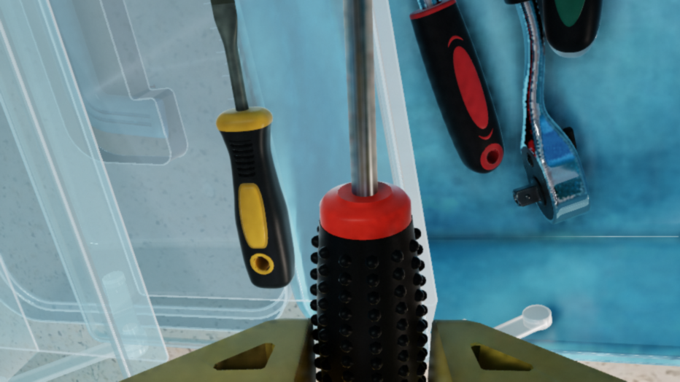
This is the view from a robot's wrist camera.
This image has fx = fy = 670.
Identify whether the ratchet wrench at x=460, y=57 is left or right of the gripper in the image. Right
Given the gripper's current pointing direction, how far ahead of the fingertips is the ratchet wrench at x=460, y=57? Roughly is fine. Approx. 0.17 m
